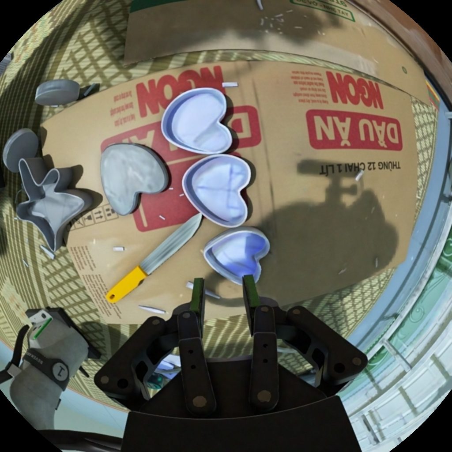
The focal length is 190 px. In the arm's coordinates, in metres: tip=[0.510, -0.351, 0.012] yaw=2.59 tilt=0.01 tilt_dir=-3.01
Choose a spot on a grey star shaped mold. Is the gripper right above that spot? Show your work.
Grey star shaped mold: at (49, 213)
Going straight down, the gripper lands at: (220, 240)
Error right in the picture ≈ -0.270 m
Error up in the picture ≈ 0.063 m
Picture right, in the arm's axes = (cos(yaw), sin(yaw)) = (cos(2.59), sin(2.59)) = (-0.852, 0.524)
Picture up, in the arm's axes = (-sin(yaw), cos(yaw)) = (-0.524, -0.852)
Move = error right × picture right + error up × picture up = -0.270 × (-0.852, 0.524) + 0.063 × (-0.524, -0.852) = (0.197, -0.195) m
Goal = tip + move = (0.510, -0.351) + (0.197, -0.195) = (0.707, -0.546) m
Distance to move = √(0.197² + (-0.195)²) = 0.277 m
Lined up (within 0.02 m)? 0.277 ≥ 0.02, so no
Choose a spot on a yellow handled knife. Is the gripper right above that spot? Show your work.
Yellow handled knife: at (180, 236)
Going straight down, the gripper lands at: (220, 240)
Error right in the picture ≈ -0.050 m
Error up in the picture ≈ 0.009 m
Picture right, in the arm's axes = (cos(yaw), sin(yaw)) = (cos(2.59), sin(2.59)) = (-0.852, 0.524)
Picture up, in the arm's axes = (-sin(yaw), cos(yaw)) = (-0.524, -0.852)
Move = error right × picture right + error up × picture up = -0.050 × (-0.852, 0.524) + 0.009 × (-0.524, -0.852) = (0.038, -0.034) m
Goal = tip + move = (0.510, -0.351) + (0.038, -0.034) = (0.548, -0.385) m
Distance to move = √(0.038² + (-0.034)²) = 0.051 m
Lined up (within 0.02 m)? 0.051 ≥ 0.02, so no
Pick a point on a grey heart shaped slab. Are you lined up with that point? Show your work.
Grey heart shaped slab: at (125, 167)
Going straight down, the gripper lands at: (220, 240)
Error right in the picture ≈ -0.109 m
Error up in the picture ≈ 0.104 m
Picture right, in the arm's axes = (cos(yaw), sin(yaw)) = (cos(2.59), sin(2.59)) = (-0.852, 0.524)
Picture up, in the arm's axes = (-sin(yaw), cos(yaw)) = (-0.524, -0.852)
Move = error right × picture right + error up × picture up = -0.109 × (-0.852, 0.524) + 0.104 × (-0.524, -0.852) = (0.038, -0.146) m
Goal = tip + move = (0.510, -0.351) + (0.038, -0.146) = (0.548, -0.497) m
Distance to move = √(0.038² + (-0.146)²) = 0.151 m
Lined up (within 0.02 m)? 0.151 ≥ 0.02, so no
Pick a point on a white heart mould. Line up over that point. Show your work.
White heart mould: at (188, 133)
Going straight down, the gripper lands at: (220, 240)
Error right in the picture ≈ -0.028 m
Error up in the picture ≈ 0.134 m
Picture right, in the arm's axes = (cos(yaw), sin(yaw)) = (cos(2.59), sin(2.59)) = (-0.852, 0.524)
Picture up, in the arm's axes = (-sin(yaw), cos(yaw)) = (-0.524, -0.852)
Move = error right × picture right + error up × picture up = -0.028 × (-0.852, 0.524) + 0.134 × (-0.524, -0.852) = (-0.046, -0.129) m
Goal = tip + move = (0.510, -0.351) + (-0.046, -0.129) = (0.464, -0.480) m
Distance to move = √((-0.046)² + (-0.129)²) = 0.137 m
Lined up before the move (within 0.02 m)? 0.137 ≥ 0.02, so no
